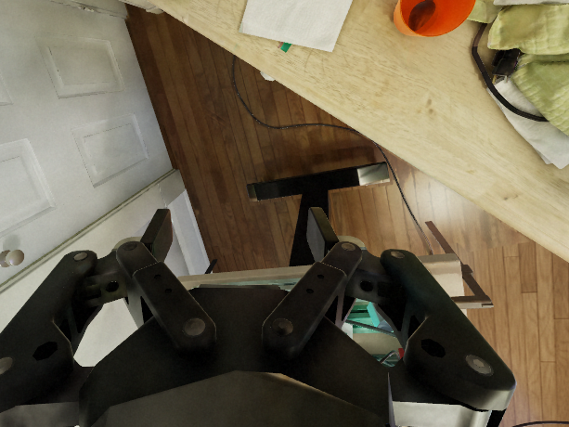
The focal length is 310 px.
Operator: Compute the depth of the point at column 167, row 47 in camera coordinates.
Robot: 1.276m
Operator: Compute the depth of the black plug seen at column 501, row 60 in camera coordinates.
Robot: 0.413m
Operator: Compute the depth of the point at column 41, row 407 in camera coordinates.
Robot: 0.082m
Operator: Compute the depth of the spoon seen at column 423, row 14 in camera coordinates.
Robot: 0.392m
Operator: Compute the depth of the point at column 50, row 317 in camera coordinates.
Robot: 0.094m
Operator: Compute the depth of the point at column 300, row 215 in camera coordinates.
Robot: 1.192m
